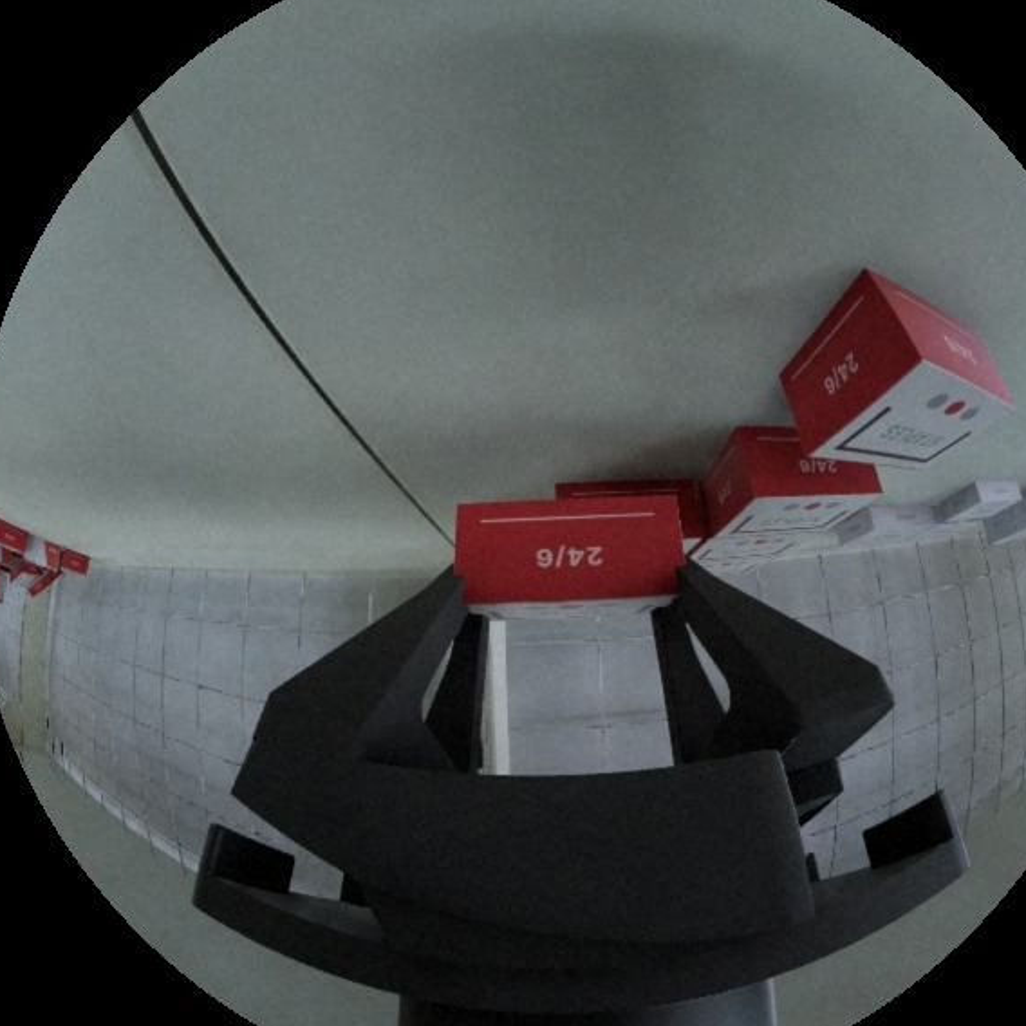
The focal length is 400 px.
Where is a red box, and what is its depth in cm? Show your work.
Location: (591, 535)
Opposite edges: (453, 563), (684, 554)
Span in the image = sqrt((684 - 453)^2 + (563 - 554)^2) = 231 px
Physical span ≈ 5.3 cm
Distance = focal length * physical span / span in the image = 400 * 5.3 / 231 = 9.2 cm
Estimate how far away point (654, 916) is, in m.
0.024
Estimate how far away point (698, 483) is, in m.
0.150
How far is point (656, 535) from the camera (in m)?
0.091
